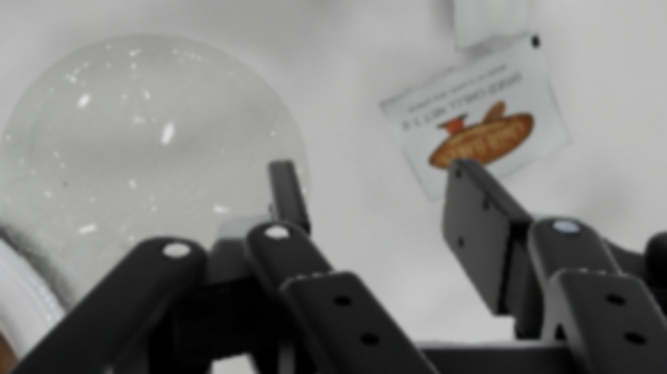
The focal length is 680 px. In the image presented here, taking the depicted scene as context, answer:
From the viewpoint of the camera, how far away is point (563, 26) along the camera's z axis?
0.270 m

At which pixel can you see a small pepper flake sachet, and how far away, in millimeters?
(501, 99), 275 millimeters

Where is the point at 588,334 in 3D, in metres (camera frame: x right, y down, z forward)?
(0.032, 0.019, 0.097)

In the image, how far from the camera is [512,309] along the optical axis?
0.143m

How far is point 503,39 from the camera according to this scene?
269 mm

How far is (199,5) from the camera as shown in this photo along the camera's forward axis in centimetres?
24.5

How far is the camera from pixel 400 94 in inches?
10.61

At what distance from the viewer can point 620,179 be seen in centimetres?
29.9

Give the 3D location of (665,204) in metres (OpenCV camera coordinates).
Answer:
(0.133, 0.006, 0.306)

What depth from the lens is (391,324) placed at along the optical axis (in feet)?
0.308

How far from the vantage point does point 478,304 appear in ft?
1.026
